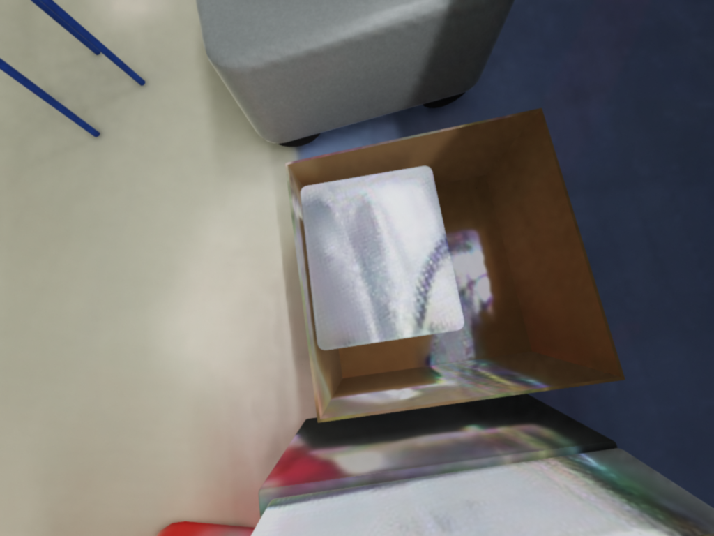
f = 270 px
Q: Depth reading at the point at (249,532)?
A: 0.536 m
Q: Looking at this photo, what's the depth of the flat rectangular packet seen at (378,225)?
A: 0.395 m
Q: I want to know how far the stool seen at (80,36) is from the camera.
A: 0.713 m
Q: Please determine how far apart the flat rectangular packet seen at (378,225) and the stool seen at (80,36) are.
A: 0.985 m
